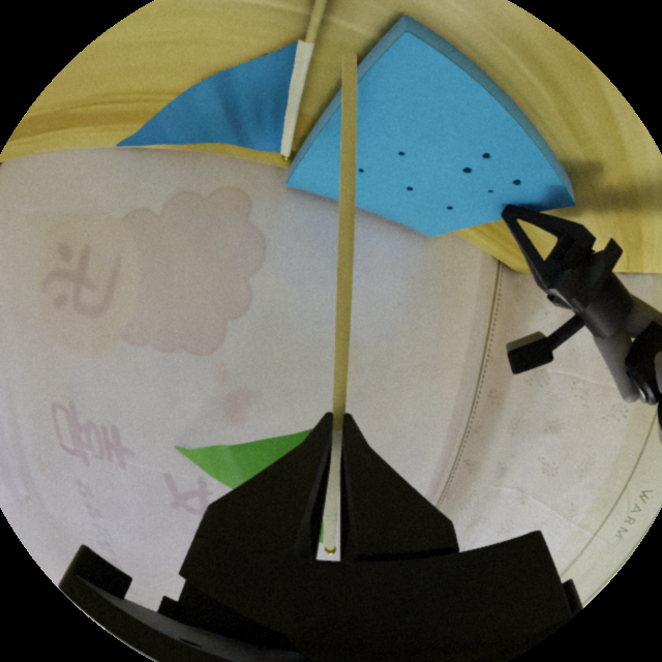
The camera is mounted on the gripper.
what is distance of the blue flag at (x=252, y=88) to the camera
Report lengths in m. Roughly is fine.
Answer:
0.12 m.
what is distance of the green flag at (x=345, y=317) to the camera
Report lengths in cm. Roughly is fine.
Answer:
9 cm.
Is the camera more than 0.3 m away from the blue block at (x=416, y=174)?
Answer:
No.
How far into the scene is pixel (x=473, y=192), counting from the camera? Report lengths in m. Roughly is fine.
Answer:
0.18 m.
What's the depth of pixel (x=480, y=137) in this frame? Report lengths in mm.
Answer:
113 mm.
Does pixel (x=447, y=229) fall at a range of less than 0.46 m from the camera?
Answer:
Yes.
